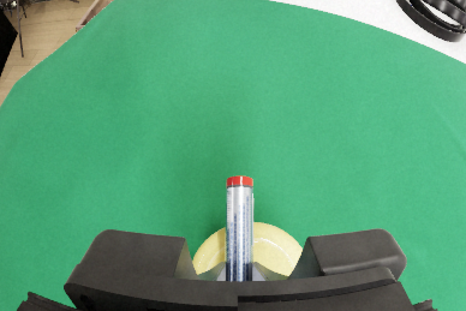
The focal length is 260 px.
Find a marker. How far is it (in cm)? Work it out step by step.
Position in the image: (236, 215)
Edges: (225, 228), (253, 228)
Apparent span = 253 − 225 = 28 px
Actual span ≈ 1.6 cm
Distance = focal length × actual span / apparent span = 260 × 1.6 / 28 = 14.9 cm
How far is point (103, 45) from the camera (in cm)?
37.5
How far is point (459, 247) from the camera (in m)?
0.21
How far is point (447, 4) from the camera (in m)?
0.37
